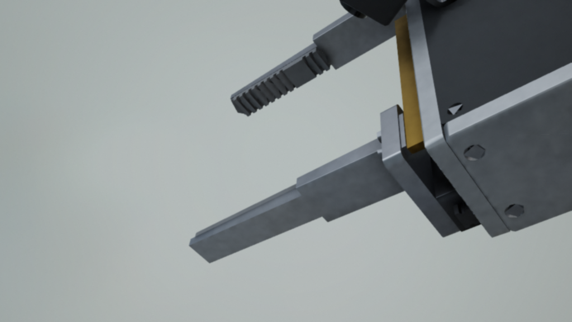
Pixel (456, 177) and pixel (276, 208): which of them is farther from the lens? Pixel (276, 208).
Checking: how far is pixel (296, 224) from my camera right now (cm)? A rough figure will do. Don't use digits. Twenty-two centimetres.
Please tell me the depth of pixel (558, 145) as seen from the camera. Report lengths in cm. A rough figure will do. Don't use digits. Sixteen centimetres.
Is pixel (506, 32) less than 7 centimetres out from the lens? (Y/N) N.
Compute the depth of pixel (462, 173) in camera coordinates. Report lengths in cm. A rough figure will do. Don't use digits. Seventeen centimetres.
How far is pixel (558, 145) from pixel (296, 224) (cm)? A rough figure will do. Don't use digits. Ten centimetres.
